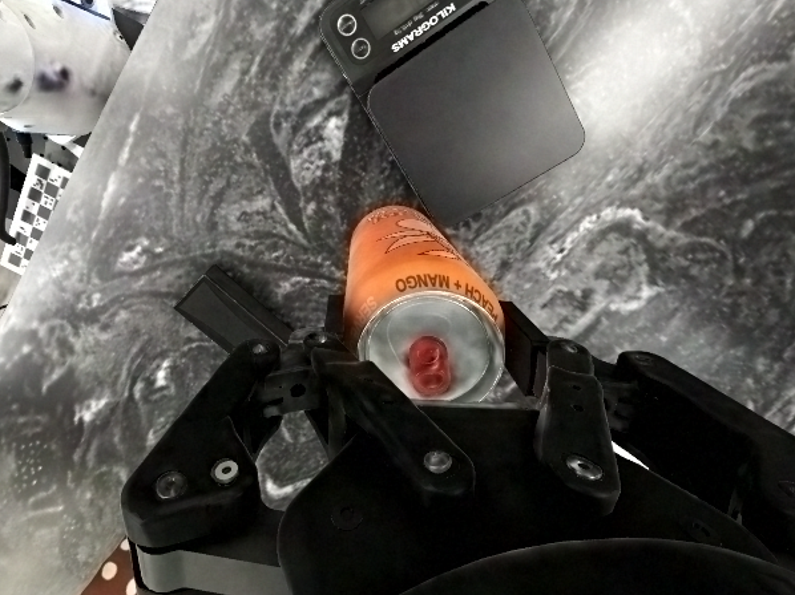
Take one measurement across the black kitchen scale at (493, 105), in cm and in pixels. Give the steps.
Physical span ≈ 13.0 cm
Opposite edges: (369, 117), (532, 21)
Span in the image = sqrt((532 - 369)^2 + (117 - 21)^2) = 189 px
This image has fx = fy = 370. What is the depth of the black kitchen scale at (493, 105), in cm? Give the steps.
Depth = focal length * physical span / span in the image = 370 * 13.0 / 189 = 25.4 cm
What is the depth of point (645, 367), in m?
0.108
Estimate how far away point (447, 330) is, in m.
0.138
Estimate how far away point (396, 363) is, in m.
0.142
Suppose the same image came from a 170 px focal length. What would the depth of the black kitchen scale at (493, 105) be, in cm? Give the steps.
Depth = focal length * physical span / span in the image = 170 * 13.0 / 189 = 11.7 cm
